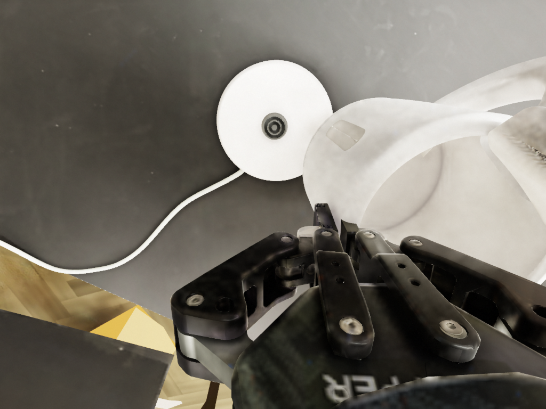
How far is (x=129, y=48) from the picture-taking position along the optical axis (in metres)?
0.308

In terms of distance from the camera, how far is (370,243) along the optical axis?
0.118 metres

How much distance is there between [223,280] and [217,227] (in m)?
0.304

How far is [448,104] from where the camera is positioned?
233 millimetres

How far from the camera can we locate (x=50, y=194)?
1.240 ft

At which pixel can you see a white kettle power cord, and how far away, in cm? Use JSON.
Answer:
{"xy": [7, 246], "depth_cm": 39.2}

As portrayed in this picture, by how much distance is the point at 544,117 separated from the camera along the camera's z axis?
0.086 meters

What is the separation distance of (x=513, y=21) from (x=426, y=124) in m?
0.282

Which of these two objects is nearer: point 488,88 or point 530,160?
point 530,160

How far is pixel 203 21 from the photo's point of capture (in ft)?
0.975

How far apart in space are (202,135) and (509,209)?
0.300m

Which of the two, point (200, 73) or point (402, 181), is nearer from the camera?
point (402, 181)

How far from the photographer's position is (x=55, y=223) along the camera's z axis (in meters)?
0.395

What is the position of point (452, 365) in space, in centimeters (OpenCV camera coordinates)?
(4.3, 3.9, 6.8)

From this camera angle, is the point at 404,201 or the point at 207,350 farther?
the point at 404,201

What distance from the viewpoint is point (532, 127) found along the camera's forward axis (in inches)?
3.43

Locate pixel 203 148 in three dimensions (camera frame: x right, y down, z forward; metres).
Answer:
(-0.085, -0.069, 0.349)

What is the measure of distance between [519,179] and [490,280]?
6.7 centimetres
